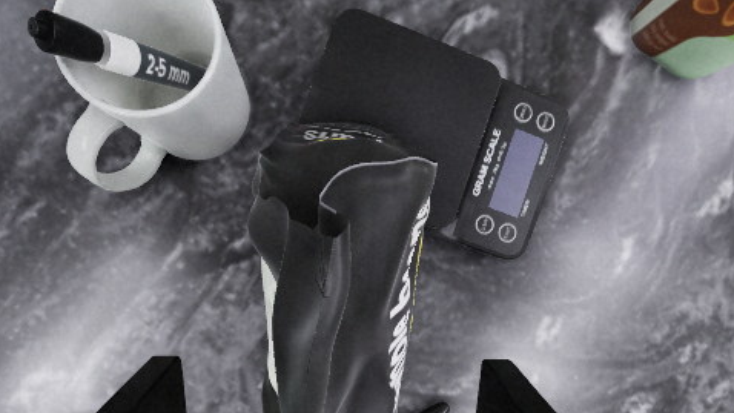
- To have my jaws aim straight at the marker at column 140, row 66, which way in my camera view: up or down?
(A) up
(B) down
- (A) up
- Sideways move to line up with the marker at column 140, row 66, please.
(A) 10.5 centimetres to the left
(B) 10.5 centimetres to the right
- (A) 10.5 centimetres to the left
- Gripper needs to go left or right to reach the point at column 102, row 60?
(A) right
(B) left
- (B) left
- How far the fingers are from the point at column 115, row 88?
(A) 42.6 centimetres
(B) 22.8 centimetres
- (B) 22.8 centimetres
- Is the point at column 102, row 60 beyond where the jaws end up after a 20 centimetres advance along their pointing direction?
(A) Yes
(B) No
- (B) No
